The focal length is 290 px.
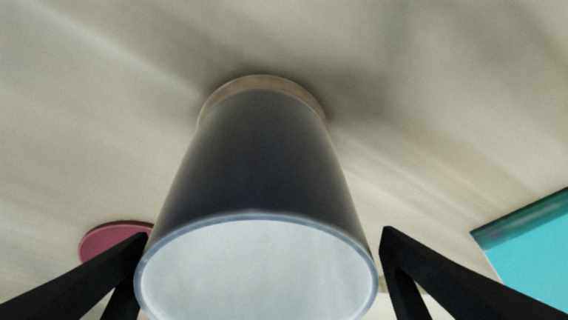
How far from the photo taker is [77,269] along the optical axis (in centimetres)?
7.8

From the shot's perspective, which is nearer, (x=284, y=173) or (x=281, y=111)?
(x=284, y=173)

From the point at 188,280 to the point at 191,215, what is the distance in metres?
0.061

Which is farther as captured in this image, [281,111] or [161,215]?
[281,111]

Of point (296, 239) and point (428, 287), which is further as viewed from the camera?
point (296, 239)

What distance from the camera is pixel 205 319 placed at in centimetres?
12.0

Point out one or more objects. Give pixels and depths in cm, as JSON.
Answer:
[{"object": "cup", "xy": [241, 216], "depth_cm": 7.3}]

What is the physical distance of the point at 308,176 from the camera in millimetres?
92

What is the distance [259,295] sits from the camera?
0.452 ft

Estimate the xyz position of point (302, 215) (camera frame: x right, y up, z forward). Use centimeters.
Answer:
(0.5, -1.4, 7.6)

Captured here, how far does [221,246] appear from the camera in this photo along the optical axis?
152 mm

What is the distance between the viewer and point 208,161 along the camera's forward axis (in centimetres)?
9.8

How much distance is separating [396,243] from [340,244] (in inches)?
1.38

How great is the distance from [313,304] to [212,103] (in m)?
0.109

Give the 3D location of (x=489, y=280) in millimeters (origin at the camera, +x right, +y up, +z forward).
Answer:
(50, -29, 70)

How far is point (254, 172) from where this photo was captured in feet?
0.286

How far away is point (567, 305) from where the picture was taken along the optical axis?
0.914 feet

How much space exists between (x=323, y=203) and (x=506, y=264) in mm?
235
